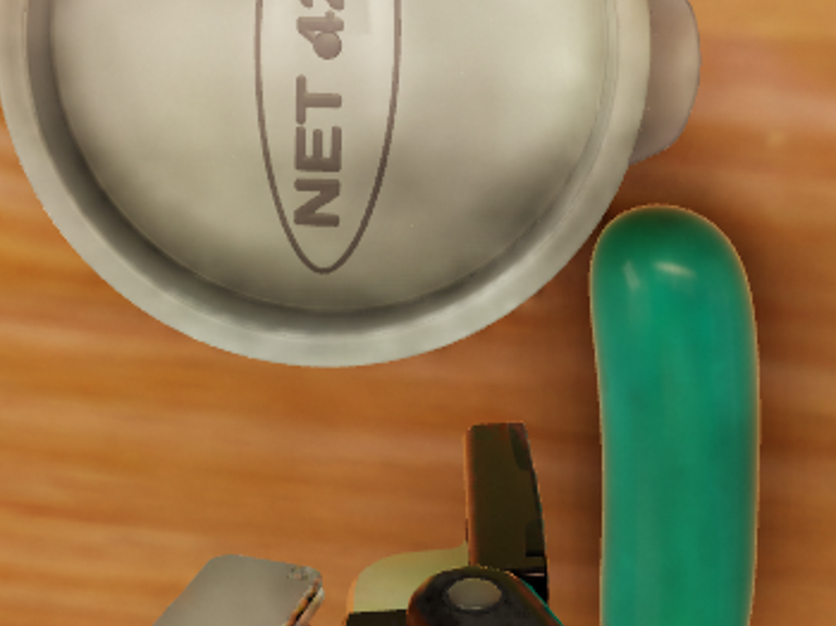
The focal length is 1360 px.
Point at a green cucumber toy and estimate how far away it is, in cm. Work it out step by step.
Pixel: (672, 522)
Endpoints: (602, 459), (759, 454)
Apparent size = √((759 - 602)² + (459 - 454)²) = 157 px
Physical size ≈ 2.1 cm
Depth = focal length · physical size / apparent size = 1360 · 2.1 / 157 = 18.2 cm
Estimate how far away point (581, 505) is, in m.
0.205
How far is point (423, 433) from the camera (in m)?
0.204
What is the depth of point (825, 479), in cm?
20.3
